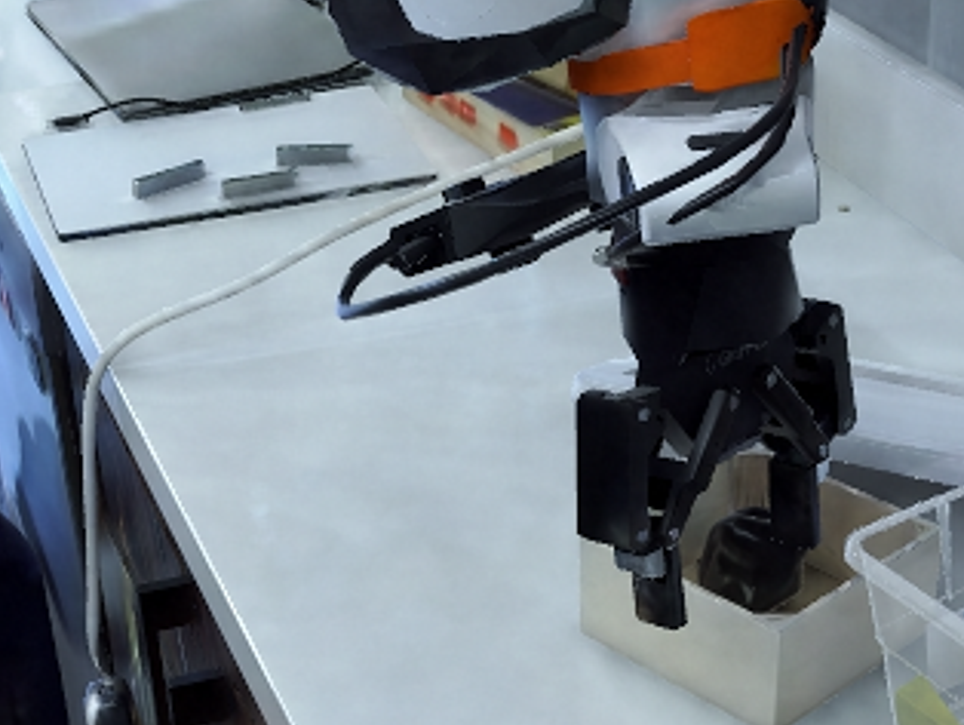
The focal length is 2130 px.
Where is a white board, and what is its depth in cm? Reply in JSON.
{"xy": [93, 176], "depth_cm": 166.7}
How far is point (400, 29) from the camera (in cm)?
74.4
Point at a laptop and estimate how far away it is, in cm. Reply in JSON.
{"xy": [124, 53], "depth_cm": 187.9}
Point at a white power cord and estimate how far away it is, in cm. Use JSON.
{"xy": [130, 336], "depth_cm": 139.6}
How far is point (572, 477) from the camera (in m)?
1.26
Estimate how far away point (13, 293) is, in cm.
186.4
